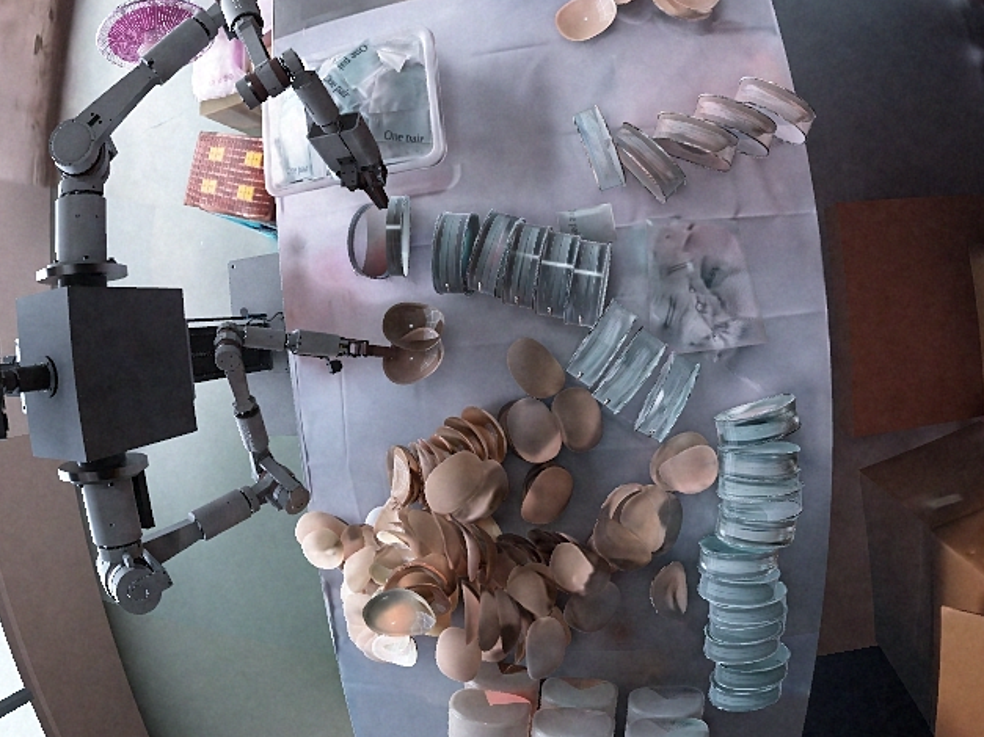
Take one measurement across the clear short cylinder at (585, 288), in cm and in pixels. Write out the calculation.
Actual span ≈ 15.5 cm
Opposite edges: (580, 326), (593, 241)
Apparent span = √((593 − 580)² + (326 − 241)²) = 86 px
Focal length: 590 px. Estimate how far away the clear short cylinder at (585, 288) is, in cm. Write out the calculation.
Distance from the camera = focal length × actual span / apparent span = 590 × 15.5 / 86 = 106.3 cm
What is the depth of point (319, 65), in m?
1.154
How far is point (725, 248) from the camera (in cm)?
104.2
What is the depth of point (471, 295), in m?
1.157
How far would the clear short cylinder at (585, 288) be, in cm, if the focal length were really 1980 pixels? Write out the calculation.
Distance from the camera = focal length × actual span / apparent span = 1980 × 15.5 / 86 = 356.9 cm
